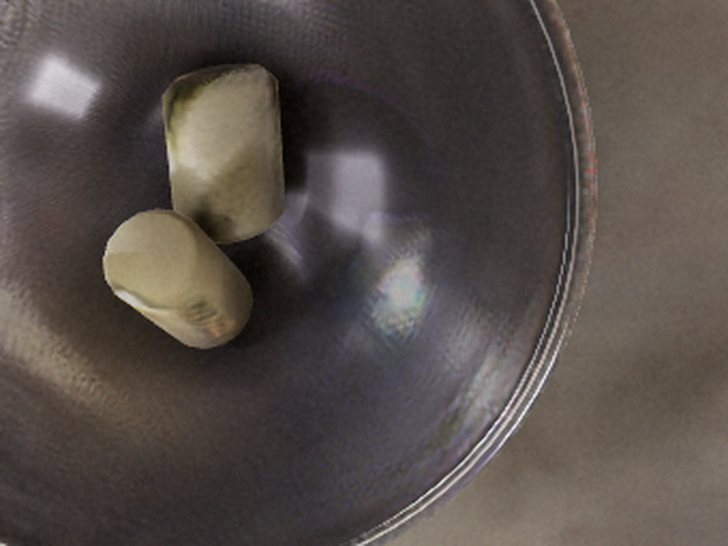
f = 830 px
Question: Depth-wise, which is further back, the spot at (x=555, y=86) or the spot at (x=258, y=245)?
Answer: spot at (x=258, y=245)

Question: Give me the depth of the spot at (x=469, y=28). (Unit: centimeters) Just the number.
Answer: 14.5

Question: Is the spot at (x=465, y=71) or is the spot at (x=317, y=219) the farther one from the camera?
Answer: spot at (x=317, y=219)

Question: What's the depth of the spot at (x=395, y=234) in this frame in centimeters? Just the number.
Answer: 18.3

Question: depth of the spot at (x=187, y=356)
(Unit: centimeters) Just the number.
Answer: 19.5

